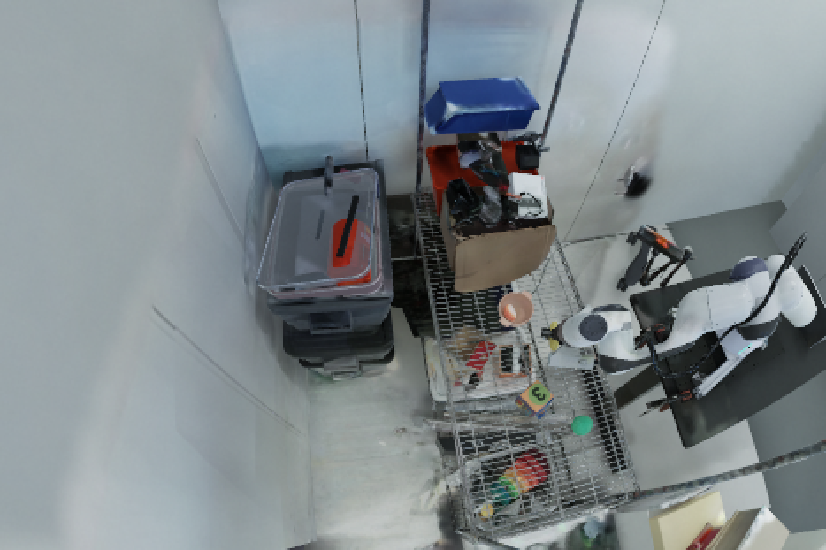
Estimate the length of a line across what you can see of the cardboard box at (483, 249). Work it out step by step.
Real size ~ 36.2 cm
Opposite edges: (444, 238), (539, 265)
Size in pixels = sqrt((539 - 444)**2 + (265 - 238)**2) = 99 px
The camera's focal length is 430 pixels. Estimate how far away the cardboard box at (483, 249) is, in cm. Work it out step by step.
Depth = focal length * real size / size in pixels = 430 * 36.2 / 99 = 157.2 cm
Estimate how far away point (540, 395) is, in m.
1.171
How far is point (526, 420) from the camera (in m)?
1.693
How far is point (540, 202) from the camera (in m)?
1.433
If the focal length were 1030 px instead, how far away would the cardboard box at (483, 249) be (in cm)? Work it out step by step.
Depth = focal length * real size / size in pixels = 1030 * 36.2 / 99 = 376.6 cm
